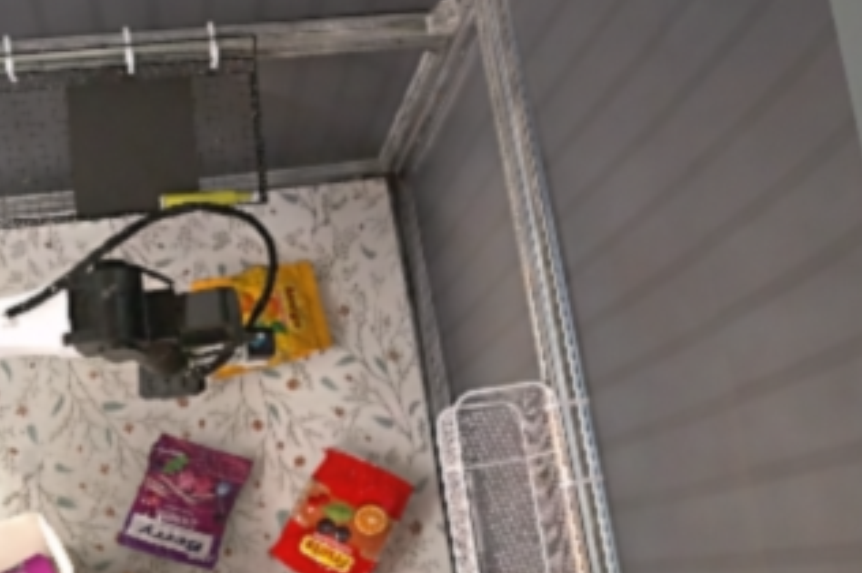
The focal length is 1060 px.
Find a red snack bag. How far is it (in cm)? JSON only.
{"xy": [342, 519], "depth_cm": 136.5}
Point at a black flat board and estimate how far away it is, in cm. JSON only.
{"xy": [126, 140], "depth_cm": 117.8}
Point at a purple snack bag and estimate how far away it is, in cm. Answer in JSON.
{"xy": [156, 519], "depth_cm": 137.0}
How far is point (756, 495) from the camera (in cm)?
73.7
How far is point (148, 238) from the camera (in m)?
1.47
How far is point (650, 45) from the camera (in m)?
0.82
